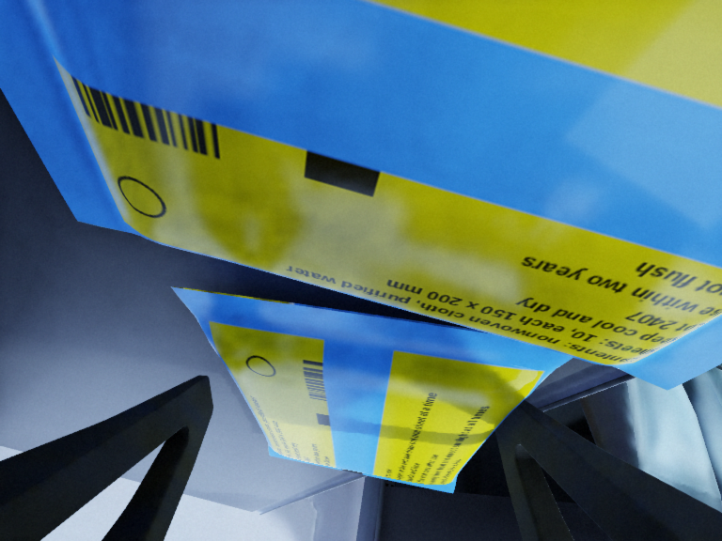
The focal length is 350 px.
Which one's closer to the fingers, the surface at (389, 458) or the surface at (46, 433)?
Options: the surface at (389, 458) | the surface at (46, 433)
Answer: the surface at (389, 458)
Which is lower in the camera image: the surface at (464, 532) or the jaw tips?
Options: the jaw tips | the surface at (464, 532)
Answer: the surface at (464, 532)
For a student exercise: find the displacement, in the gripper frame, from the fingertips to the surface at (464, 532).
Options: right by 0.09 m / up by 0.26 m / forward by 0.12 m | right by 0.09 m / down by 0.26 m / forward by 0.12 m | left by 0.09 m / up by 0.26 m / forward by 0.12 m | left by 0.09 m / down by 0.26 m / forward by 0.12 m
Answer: right by 0.09 m / down by 0.26 m / forward by 0.12 m
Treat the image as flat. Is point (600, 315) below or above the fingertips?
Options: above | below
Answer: above
